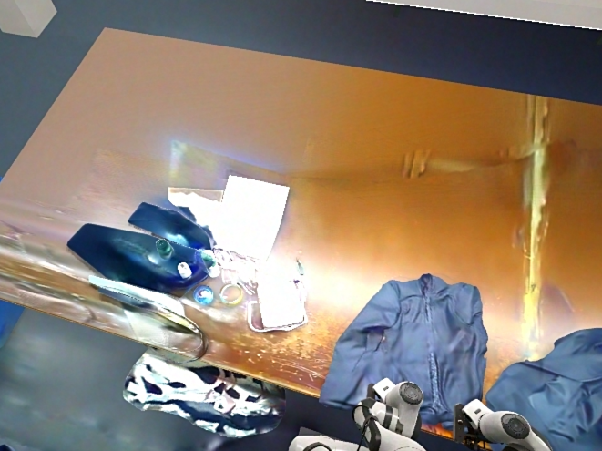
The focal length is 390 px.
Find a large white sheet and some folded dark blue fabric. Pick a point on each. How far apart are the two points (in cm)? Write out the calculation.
Large white sheet: at (241, 207), depth ≈ 193.0 cm
Folded dark blue fabric: at (170, 229), depth ≈ 183.3 cm
Offset across the image ≈ 34.7 cm
Depth offset = 193.0 - 183.3 = 9.7 cm
Total distance = sqrt(offset across the image^2 + depth offset^2) = sqrt(34.7^2 + 9.7^2) = 36.0 cm
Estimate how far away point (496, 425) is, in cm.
113.1
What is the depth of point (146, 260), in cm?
178.7
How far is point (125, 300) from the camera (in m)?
1.722
